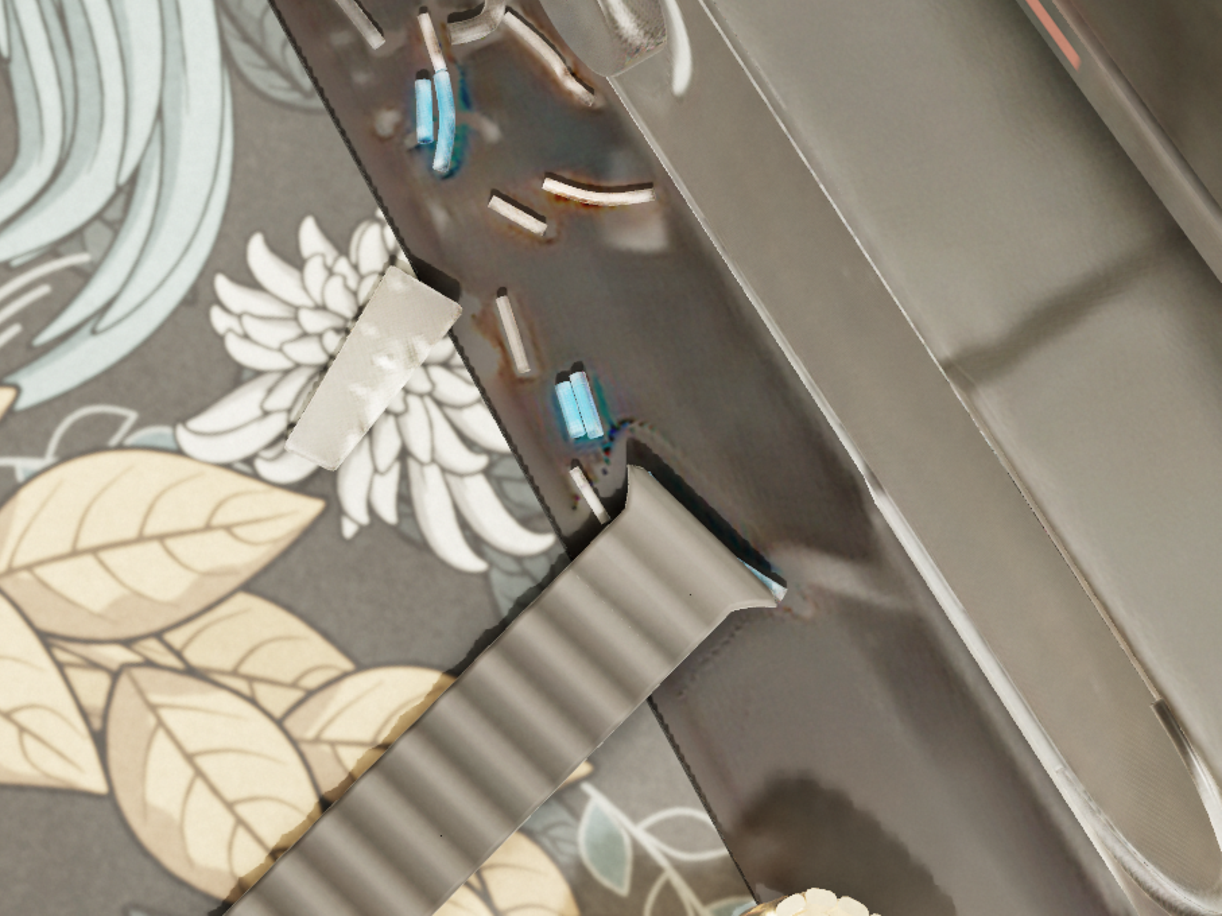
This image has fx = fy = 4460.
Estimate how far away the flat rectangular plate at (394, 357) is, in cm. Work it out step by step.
Real size ≈ 3.2 cm
Opposite edges: (321, 465), (427, 285)
Size in the image = √((427 − 321)² + (465 − 285)²) = 209 px
Distance = focal length × real size ÷ size in the image = 4460 × 3.2 ÷ 209 = 68.3 cm
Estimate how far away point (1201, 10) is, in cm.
54.8
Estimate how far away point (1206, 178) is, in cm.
57.4
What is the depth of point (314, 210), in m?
0.66
